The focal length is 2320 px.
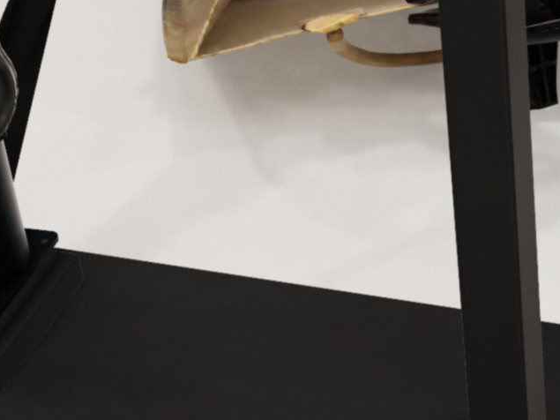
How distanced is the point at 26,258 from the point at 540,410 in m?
0.314

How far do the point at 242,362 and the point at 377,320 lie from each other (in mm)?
78

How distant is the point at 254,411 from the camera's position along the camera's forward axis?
3.966 ft

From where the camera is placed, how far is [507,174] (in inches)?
40.58

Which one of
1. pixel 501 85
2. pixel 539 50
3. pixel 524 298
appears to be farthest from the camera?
pixel 539 50

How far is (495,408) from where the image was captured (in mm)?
1112

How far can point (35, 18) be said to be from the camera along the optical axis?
52.45 inches

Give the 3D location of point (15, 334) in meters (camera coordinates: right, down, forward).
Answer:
(-0.143, 0.068, 1.254)

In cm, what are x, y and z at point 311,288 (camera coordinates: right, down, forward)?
(1.8, 4.4, 129.4)

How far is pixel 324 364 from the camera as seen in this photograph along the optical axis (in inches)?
48.64

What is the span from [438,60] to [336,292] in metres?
0.376

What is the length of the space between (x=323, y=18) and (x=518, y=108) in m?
0.471

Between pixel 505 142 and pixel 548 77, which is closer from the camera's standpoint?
pixel 505 142

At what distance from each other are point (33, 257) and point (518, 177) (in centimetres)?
34.8

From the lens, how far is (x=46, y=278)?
1.295m

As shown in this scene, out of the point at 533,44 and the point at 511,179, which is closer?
the point at 511,179

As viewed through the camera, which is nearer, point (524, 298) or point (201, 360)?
point (524, 298)

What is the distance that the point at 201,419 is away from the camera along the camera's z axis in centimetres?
120.8

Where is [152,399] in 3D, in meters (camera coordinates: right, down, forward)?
(-0.068, 0.100, 1.226)

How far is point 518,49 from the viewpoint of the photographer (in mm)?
1011

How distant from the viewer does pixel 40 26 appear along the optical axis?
1334mm

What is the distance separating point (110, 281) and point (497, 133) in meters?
0.363

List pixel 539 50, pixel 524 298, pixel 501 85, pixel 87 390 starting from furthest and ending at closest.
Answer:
pixel 539 50, pixel 87 390, pixel 524 298, pixel 501 85
